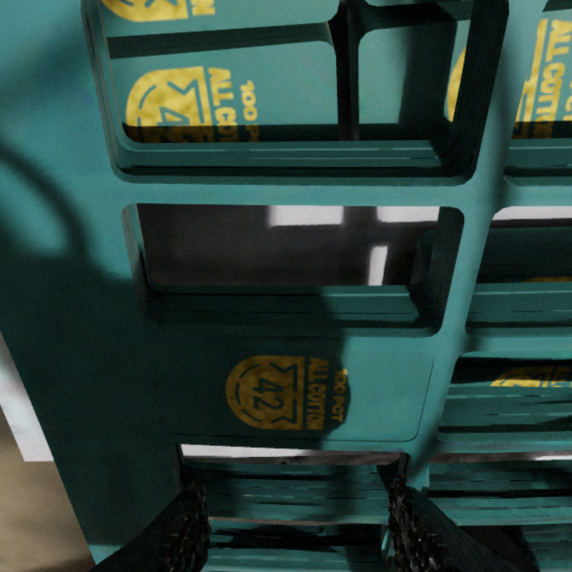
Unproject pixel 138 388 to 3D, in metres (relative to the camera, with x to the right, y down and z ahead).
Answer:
(-0.043, 0.030, 0.176)

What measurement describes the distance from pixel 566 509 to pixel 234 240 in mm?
156

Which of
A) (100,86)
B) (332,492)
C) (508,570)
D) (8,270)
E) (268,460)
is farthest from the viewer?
(268,460)

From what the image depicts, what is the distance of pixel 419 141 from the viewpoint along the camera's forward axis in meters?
0.147

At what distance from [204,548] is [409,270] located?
125 mm

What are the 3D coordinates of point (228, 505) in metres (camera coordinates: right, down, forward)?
(-0.021, 0.080, 0.219)

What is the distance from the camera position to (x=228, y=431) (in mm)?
188

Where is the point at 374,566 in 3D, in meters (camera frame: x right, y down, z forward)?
(0.036, 0.116, 0.246)

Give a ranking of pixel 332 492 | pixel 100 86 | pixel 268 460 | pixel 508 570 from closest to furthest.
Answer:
pixel 508 570, pixel 100 86, pixel 332 492, pixel 268 460

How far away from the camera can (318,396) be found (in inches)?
6.91

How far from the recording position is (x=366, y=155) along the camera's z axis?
0.471ft

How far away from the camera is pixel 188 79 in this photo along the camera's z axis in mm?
152

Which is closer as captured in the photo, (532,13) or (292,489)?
(532,13)

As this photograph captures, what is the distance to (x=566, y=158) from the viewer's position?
143 millimetres

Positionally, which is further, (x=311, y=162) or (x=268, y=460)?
(x=268, y=460)

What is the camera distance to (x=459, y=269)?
0.479ft

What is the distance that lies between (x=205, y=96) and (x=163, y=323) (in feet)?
0.202

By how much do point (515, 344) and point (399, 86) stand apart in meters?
0.075

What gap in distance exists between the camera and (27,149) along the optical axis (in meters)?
0.129

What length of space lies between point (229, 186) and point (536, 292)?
0.096 metres

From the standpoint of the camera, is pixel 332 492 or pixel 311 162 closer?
pixel 311 162

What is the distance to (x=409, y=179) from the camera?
0.134 m

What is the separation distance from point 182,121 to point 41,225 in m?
0.046
